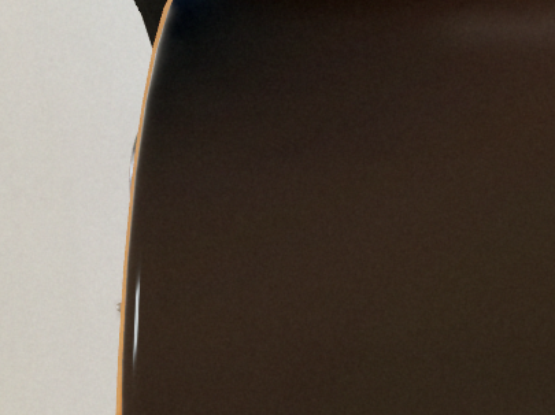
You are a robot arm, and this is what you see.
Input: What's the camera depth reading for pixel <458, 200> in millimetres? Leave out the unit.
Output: 68
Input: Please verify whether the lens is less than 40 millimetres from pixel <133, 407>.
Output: no
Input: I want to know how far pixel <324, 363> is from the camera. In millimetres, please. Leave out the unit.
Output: 65
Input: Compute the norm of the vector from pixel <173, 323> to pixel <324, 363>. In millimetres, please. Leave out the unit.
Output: 13
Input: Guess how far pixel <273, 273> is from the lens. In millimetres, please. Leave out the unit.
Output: 67
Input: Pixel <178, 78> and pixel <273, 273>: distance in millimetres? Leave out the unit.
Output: 23
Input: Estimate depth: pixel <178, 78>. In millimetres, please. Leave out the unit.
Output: 78
